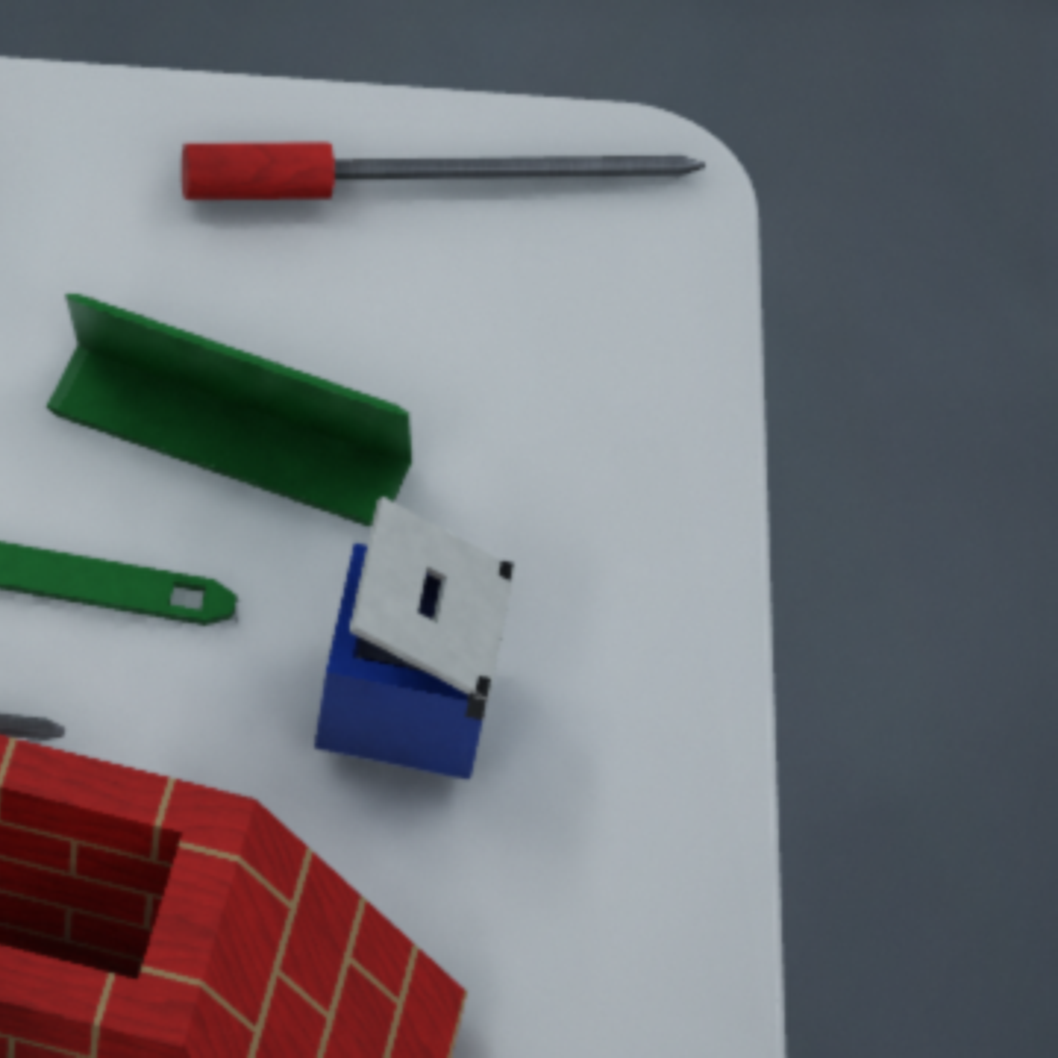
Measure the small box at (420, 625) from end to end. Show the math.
True size ≈ 6.5 cm
Opposite edges: (390, 764), (441, 529)
Size in pixels = √((441 − 390)² + (764 − 529)²) = 240 px
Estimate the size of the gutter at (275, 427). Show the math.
True size ≈ 9.9 cm
Opposite edges: (71, 356), (405, 473)
Size in pixels = √((405 − 71)² + (473 − 356)²) = 354 px
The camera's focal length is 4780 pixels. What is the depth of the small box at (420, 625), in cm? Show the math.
Depth = focal length × true size ÷ size in pixels = 4780 × 6.5 ÷ 240 = 129.5 cm
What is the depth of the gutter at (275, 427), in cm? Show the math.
Depth = focal length × true size ÷ size in pixels = 4780 × 9.9 ÷ 354 = 133.7 cm
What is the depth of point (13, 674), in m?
1.274
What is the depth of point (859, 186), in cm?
242.1
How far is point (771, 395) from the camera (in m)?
2.340
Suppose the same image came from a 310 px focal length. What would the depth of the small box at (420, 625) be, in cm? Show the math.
Depth = focal length × true size ÷ size in pixels = 310 × 6.5 ÷ 240 = 8.4 cm
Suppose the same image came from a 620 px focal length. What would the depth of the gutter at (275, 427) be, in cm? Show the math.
Depth = focal length × true size ÷ size in pixels = 620 × 9.9 ÷ 354 = 17.3 cm
